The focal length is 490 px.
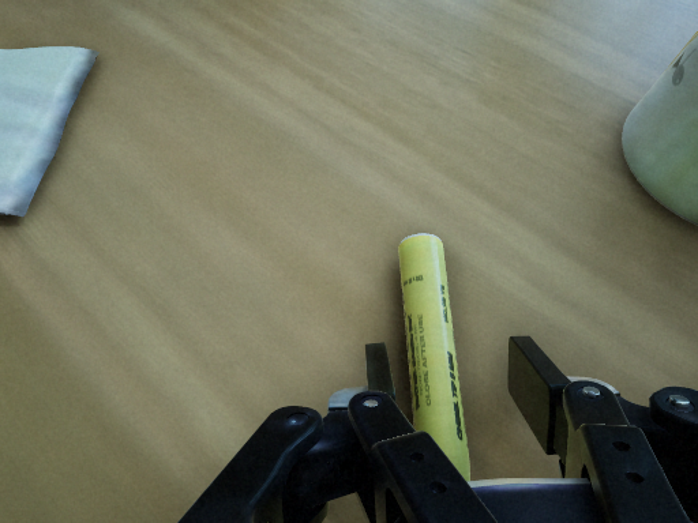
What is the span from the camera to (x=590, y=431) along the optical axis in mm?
101

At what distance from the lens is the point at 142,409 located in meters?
0.180

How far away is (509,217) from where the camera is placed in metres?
0.220

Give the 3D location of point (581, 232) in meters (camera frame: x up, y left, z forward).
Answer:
(0.013, -0.102, 0.215)

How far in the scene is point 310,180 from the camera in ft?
0.767

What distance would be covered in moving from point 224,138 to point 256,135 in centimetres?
1.7

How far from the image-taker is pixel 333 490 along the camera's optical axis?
12.0 cm

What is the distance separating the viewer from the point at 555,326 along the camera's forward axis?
0.193 m

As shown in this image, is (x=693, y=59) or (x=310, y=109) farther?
(x=310, y=109)

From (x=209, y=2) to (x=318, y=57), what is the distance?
91 millimetres

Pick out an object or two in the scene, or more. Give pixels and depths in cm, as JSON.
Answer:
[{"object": "yellow marker", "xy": [438, 407], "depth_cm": 16.0}]

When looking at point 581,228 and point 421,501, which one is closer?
point 421,501

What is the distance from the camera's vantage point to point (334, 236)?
21.7 cm

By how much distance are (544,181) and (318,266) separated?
4.50 inches

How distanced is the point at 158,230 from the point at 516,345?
159 millimetres

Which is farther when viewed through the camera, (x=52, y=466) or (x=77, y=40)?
(x=77, y=40)

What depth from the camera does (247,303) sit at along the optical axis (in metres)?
0.201

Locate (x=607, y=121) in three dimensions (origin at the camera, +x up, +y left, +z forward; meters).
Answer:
(0.071, -0.131, 0.249)
